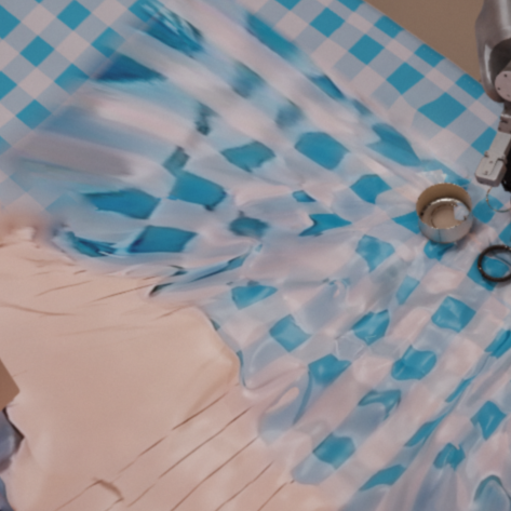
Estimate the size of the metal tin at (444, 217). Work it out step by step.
Physical size ≈ 11.3 cm
Edge pixels: (444, 182), (444, 242)
Apparent size = 242 - 182 = 60 px
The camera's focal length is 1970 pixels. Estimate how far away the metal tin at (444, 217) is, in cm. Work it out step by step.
Distance from the camera = focal length · physical size / apparent size = 1970 · 11.3 / 60 = 371.0 cm
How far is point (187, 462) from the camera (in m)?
3.521
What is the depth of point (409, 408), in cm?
350.9
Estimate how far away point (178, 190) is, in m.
3.784
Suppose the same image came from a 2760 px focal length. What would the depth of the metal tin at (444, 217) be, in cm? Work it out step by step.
Distance from the camera = focal length · physical size / apparent size = 2760 · 11.3 / 60 = 519.8 cm
